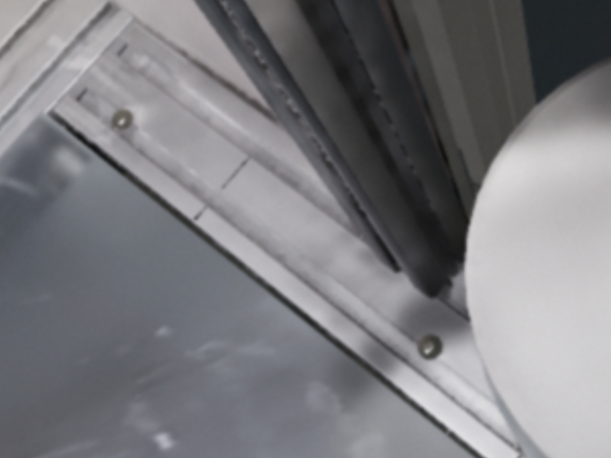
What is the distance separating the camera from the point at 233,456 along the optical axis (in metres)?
0.432

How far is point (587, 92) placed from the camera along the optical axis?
0.251 metres

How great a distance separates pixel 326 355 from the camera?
1.428 ft

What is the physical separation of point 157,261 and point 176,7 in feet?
0.368

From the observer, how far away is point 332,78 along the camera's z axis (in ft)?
0.856

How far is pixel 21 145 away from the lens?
1.684 ft

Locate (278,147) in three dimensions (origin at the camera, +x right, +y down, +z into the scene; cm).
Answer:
(-1.2, -3.7, 47.8)

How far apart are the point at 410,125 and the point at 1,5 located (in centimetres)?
31.6

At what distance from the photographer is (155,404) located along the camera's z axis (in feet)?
1.473

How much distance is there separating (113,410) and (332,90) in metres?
0.237

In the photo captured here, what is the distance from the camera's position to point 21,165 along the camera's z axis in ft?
1.671

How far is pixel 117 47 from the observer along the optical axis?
0.531 metres

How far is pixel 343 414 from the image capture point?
1.394 feet

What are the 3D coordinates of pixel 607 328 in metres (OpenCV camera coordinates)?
(0.068, 0.023, 0.230)

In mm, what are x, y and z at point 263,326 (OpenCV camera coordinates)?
(-18, 42, 447)
